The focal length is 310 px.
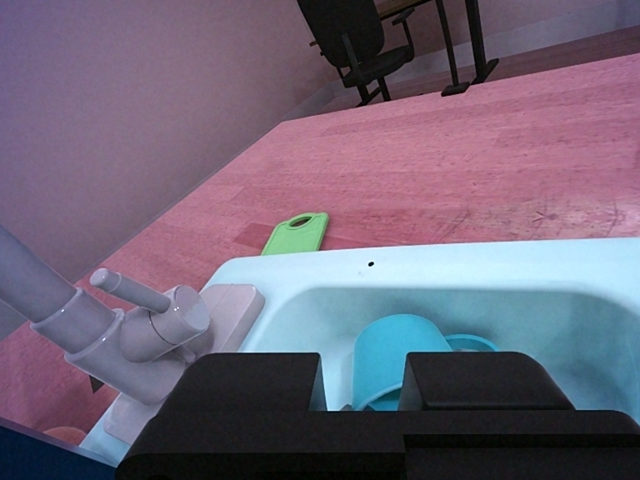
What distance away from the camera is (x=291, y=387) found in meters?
0.042

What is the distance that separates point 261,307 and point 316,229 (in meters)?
0.235

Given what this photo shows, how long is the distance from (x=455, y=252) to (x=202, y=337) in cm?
14.4

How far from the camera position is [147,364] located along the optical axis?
152 mm

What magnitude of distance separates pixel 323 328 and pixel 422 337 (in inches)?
3.21

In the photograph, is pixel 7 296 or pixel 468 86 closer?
pixel 7 296

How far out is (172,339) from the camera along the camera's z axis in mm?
146

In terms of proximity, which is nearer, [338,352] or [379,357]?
[379,357]

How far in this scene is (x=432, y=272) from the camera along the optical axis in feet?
0.495

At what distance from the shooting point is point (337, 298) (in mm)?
186

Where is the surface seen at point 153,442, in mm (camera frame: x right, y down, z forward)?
(-18, 22, 36)

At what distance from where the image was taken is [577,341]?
0.127m

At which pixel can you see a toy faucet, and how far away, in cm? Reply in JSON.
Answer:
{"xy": [157, 349], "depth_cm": 14.7}

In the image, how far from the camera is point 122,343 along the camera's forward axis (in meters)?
0.144

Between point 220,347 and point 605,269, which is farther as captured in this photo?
point 220,347

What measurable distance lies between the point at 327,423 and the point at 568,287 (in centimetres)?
12.5

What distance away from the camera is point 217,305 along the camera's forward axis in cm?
19.8

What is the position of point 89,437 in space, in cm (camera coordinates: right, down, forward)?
(-12.0, 10.5, 18.0)
